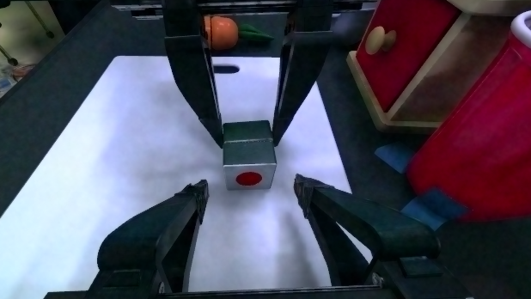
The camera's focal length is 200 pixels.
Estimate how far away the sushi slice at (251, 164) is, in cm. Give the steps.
True size ≈ 3.6 cm
Opposite edges: (223, 166), (276, 164)
Size in the image = √((276 − 223)² + (166 − 164)²) = 53 px
Distance = focal length × true size ÷ size in the image = 200 × 3.6 ÷ 53 = 13.6 cm
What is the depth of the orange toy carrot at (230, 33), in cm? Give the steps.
True size ≈ 8.0 cm
Opposite edges: (211, 33), (264, 33)
Size in the image = 264 − 211 = 53 px
Distance = focal length × true size ÷ size in the image = 200 × 8.0 ÷ 53 = 30.2 cm
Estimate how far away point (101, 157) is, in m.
0.188
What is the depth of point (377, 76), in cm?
22.3
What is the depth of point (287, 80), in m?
0.127
